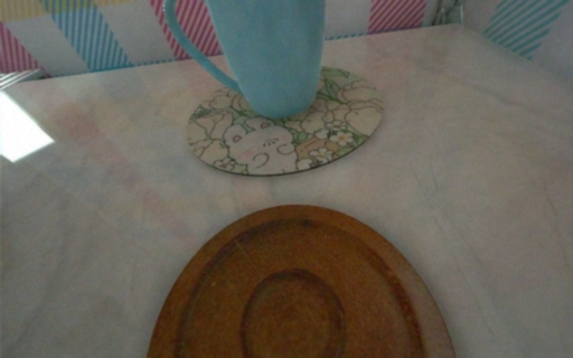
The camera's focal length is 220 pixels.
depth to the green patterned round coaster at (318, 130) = 18 cm
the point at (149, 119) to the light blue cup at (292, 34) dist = 18 cm
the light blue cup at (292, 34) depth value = 14 cm
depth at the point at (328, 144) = 16 cm
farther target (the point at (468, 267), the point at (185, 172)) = the point at (185, 172)
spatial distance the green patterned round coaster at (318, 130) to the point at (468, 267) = 12 cm
